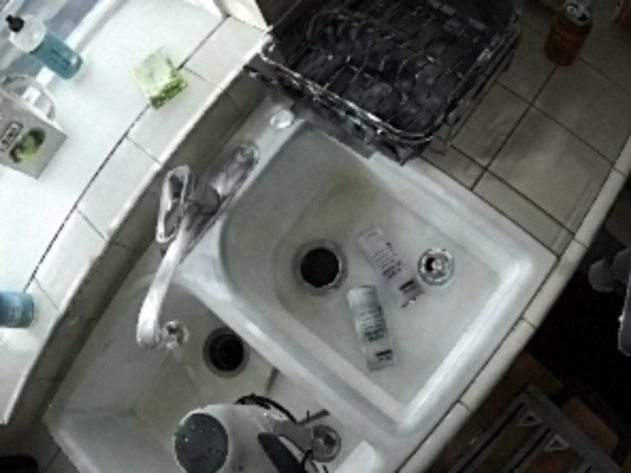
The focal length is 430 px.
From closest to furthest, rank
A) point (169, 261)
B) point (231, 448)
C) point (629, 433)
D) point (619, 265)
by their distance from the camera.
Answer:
point (619, 265)
point (231, 448)
point (169, 261)
point (629, 433)

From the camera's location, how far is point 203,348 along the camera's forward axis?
0.943 metres

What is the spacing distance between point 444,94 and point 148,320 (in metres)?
0.564

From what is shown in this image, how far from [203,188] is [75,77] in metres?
0.411

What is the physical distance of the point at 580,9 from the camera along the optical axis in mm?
551

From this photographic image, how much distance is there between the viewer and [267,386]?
34.55 inches

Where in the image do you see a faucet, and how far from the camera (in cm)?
(237, 167), 71.7 cm

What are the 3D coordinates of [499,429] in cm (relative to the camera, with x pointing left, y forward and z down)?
(-34.0, 68.5, 34.6)

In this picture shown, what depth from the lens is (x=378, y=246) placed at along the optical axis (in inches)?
31.31

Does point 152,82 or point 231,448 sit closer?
point 231,448

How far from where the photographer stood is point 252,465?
0.399 meters

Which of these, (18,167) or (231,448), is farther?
(18,167)

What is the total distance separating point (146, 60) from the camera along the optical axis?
27.66 inches

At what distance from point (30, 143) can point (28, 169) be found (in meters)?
0.056

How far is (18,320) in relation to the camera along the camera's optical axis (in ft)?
1.994

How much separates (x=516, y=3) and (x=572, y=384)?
26.22 inches

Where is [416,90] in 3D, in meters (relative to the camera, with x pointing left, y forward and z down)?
(-0.167, 0.682, -0.245)

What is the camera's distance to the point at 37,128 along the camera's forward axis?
2.148 ft
